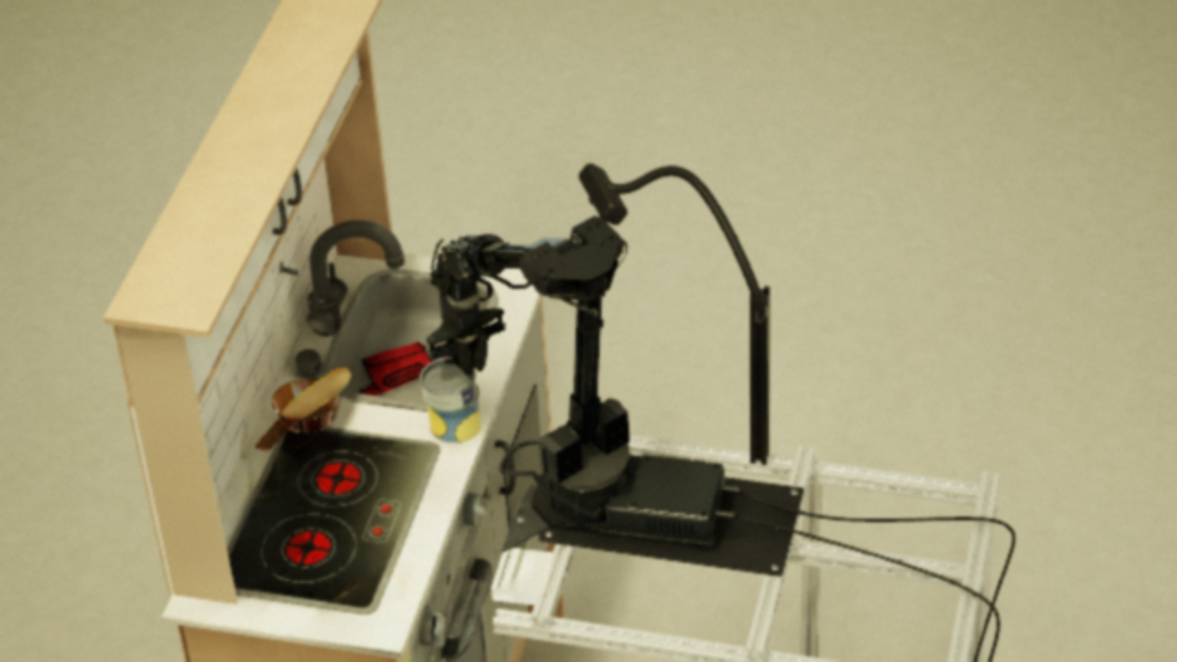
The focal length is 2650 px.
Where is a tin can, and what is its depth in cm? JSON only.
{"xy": [469, 396], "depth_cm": 311.0}
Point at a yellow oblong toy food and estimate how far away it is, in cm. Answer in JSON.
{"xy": [322, 394], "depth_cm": 317.2}
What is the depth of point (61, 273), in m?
4.49
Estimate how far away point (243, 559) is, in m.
3.02
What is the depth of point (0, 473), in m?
4.13
